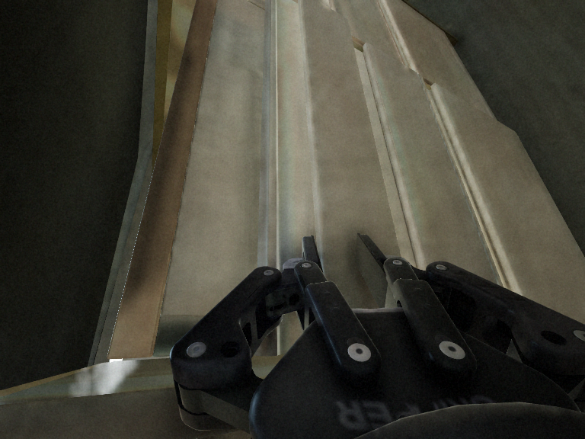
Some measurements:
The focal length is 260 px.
The distance from the camera to the spot at column 583, row 3 is 53 centimetres.
From the lens, the spot at column 493, row 328 is about 11 centimetres away.
The 3D distance between the spot at column 493, row 328 and the spot at column 72, row 206 comes to 66 centimetres.
Between the spot at column 72, row 206 and the spot at column 234, row 165, the nearer to the camera turns out to be the spot at column 234, row 165.
Looking through the camera, the spot at column 57, row 261 is about 48 centimetres away.
Given the spot at column 340, row 27 and the spot at column 348, row 273, the farther one from the lens is the spot at column 340, row 27.
